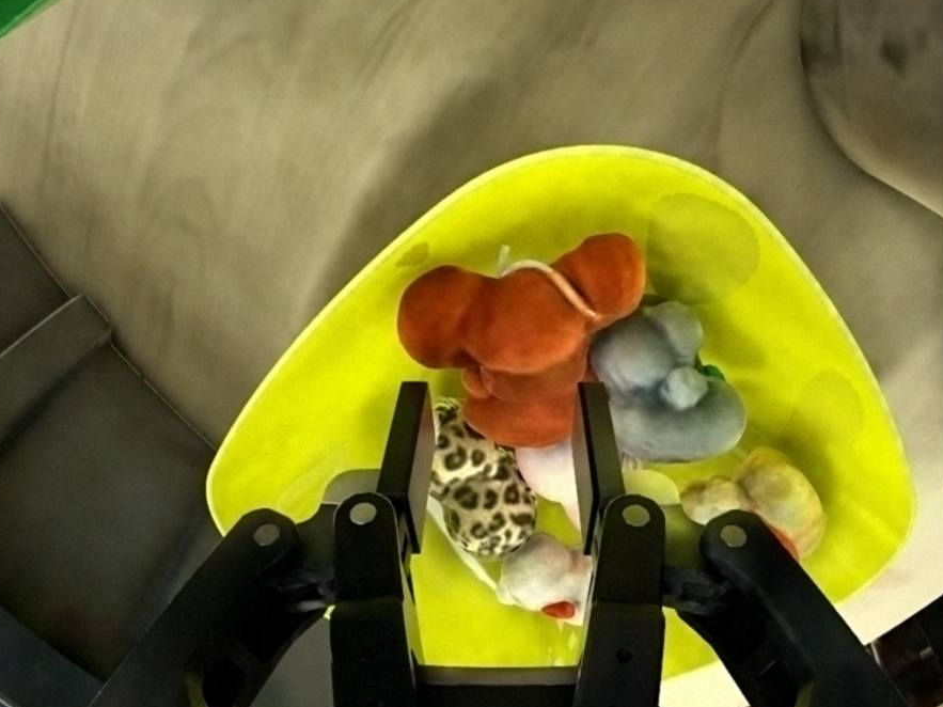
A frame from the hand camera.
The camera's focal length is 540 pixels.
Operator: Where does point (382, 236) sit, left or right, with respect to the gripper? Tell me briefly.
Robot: My answer: left.
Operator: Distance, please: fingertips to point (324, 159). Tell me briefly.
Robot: About 10.8 cm straight-line.
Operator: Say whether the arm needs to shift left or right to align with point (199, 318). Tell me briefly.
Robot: Left, that's it.
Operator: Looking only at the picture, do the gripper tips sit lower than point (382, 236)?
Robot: Yes.
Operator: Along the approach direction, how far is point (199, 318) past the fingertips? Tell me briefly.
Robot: Something like 7.6 cm.
